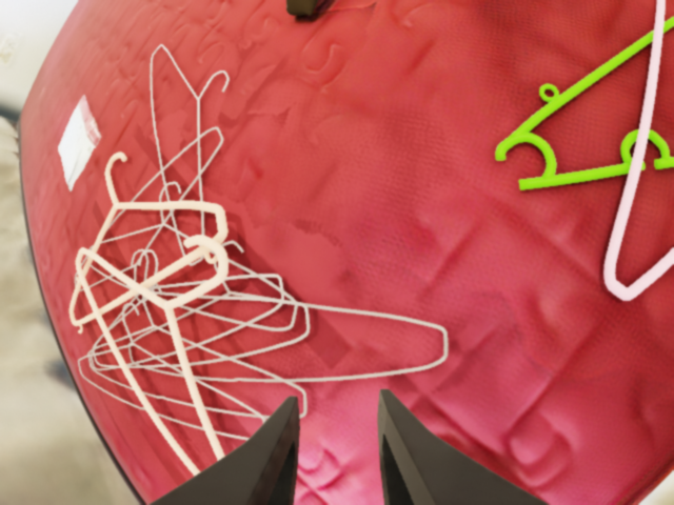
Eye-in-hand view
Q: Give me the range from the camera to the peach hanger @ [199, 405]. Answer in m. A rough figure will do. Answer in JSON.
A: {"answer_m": 0.29}
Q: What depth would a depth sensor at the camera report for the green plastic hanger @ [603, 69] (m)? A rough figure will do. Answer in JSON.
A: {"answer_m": 0.18}
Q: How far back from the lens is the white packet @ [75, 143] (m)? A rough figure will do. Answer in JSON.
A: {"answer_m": 0.52}
